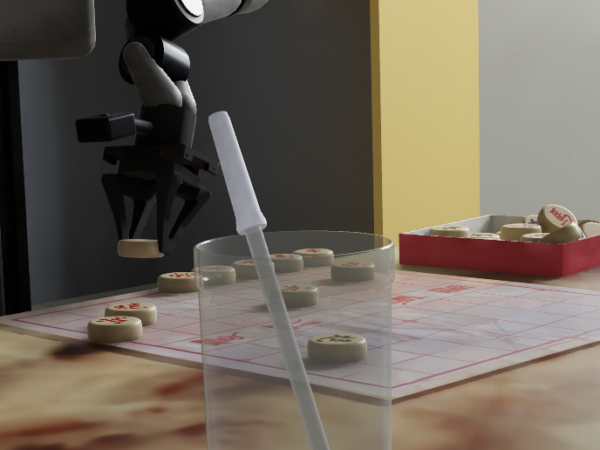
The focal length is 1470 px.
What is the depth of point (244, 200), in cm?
63.6
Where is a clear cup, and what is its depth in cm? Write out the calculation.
Position in the image: (309, 405)
Edges: (204, 395), (391, 395)
Size in pixels = 391 − 204 = 187 px
Physical size ≈ 7.7 cm
Depth = focal length × physical size / size in pixels = 1470 × 7.7 / 187 = 60.5 cm
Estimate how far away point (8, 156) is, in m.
1.77
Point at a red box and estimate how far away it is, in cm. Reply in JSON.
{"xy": [494, 254], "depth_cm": 155.6}
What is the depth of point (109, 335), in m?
1.22
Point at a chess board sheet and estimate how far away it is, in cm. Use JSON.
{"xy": [464, 339], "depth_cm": 119.5}
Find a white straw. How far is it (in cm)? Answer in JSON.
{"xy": [235, 178], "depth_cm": 63.9}
